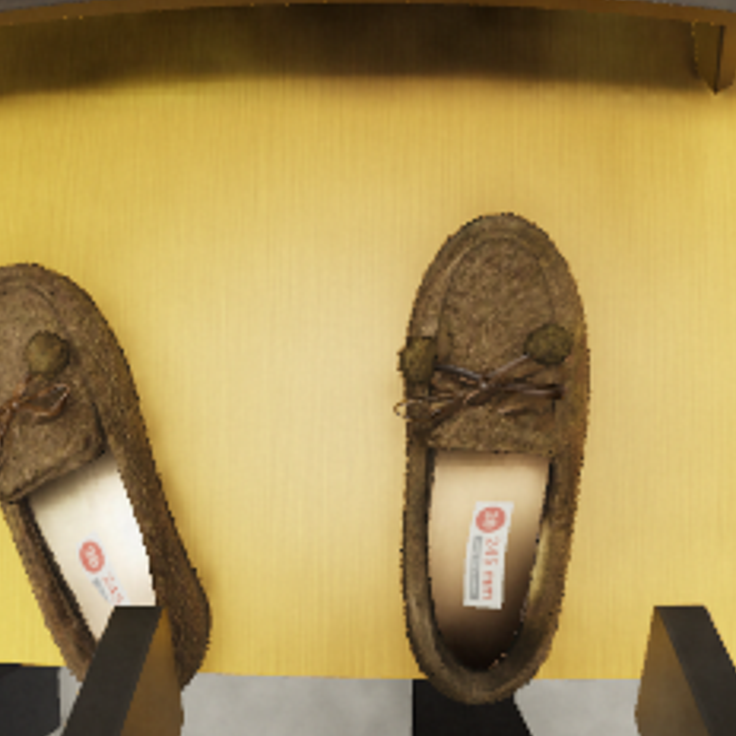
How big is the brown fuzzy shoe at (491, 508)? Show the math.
Physical size ≈ 24.0 cm
Opposite edges: (491, 213), (491, 701)
Apparent size = 701 - 213 = 488 px
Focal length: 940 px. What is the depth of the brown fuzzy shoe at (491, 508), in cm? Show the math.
Distance from the camera = focal length × physical size / apparent size = 940 × 24.0 / 488 = 46.2 cm
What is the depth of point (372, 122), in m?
0.505
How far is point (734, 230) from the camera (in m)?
0.505
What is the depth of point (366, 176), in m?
0.507
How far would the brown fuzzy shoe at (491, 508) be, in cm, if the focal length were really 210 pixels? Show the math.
Distance from the camera = focal length × physical size / apparent size = 210 × 24.0 / 488 = 10.3 cm
